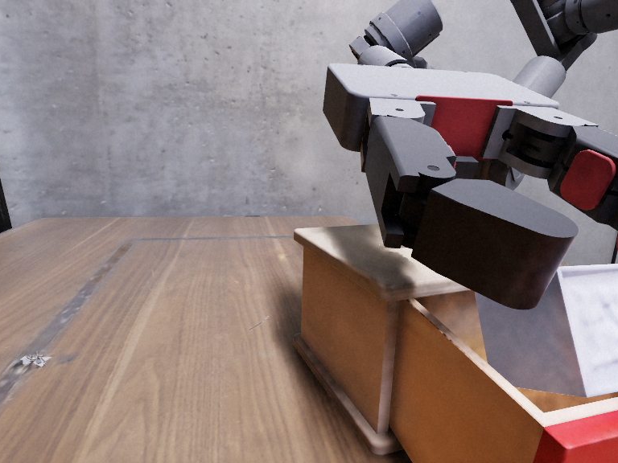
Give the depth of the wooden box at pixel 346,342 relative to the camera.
279 mm
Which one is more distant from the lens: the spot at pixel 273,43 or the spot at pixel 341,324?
The spot at pixel 273,43
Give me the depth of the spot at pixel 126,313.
423 mm
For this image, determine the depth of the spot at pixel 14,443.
241 mm
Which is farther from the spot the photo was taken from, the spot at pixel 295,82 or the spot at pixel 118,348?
The spot at pixel 295,82
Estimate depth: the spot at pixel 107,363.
329 mm
